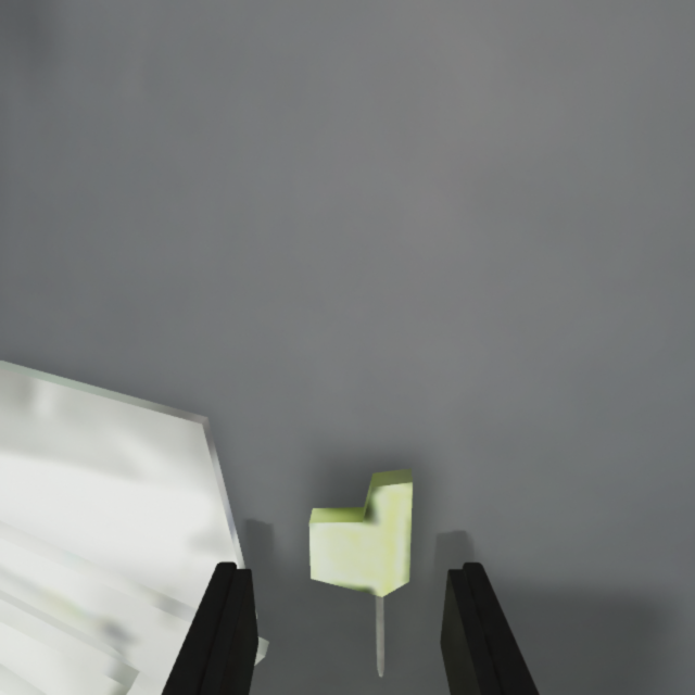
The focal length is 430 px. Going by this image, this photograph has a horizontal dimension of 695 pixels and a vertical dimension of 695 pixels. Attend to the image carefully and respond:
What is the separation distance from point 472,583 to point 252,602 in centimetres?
4.5

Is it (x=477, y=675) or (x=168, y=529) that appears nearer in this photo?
(x=477, y=675)

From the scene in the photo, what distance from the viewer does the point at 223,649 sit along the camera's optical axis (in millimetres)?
72

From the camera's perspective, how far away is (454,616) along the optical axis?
83 millimetres

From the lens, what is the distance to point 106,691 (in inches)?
4.14

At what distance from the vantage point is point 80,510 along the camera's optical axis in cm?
10.9

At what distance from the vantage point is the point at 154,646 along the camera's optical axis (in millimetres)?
117

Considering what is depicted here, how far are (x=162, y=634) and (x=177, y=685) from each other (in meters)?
0.06

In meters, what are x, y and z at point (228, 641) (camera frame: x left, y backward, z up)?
(0.020, -0.074, -0.050)

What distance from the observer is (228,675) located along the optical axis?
0.07m

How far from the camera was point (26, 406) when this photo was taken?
99 millimetres

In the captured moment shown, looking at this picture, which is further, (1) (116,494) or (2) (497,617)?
(1) (116,494)

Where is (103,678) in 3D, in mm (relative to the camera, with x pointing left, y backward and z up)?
(58, -103, -79)

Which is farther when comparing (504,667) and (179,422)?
(179,422)

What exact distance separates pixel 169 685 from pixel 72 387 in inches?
2.46

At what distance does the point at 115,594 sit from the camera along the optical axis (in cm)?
11.1

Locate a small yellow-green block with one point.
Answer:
(374, 547)
